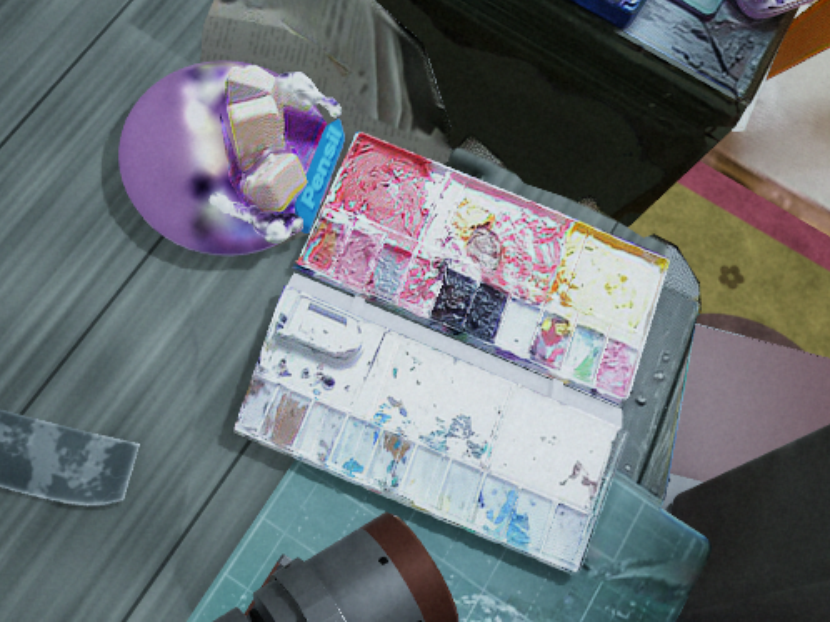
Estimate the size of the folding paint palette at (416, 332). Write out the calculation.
Physical span ≈ 29.2 cm
Opposite edges: (290, 281), (621, 416)
Span in the image = sqrt((621 - 290)^2 + (416 - 281)^2) = 357 px
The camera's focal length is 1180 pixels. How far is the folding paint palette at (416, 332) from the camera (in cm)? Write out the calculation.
Distance = focal length * physical span / span in the image = 1180 * 29.2 / 357 = 96.5 cm
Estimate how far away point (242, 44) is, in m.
1.044
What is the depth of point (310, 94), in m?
0.988
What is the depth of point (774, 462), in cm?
114.3
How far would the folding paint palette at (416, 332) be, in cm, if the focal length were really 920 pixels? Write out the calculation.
Distance = focal length * physical span / span in the image = 920 * 29.2 / 357 = 75.2 cm
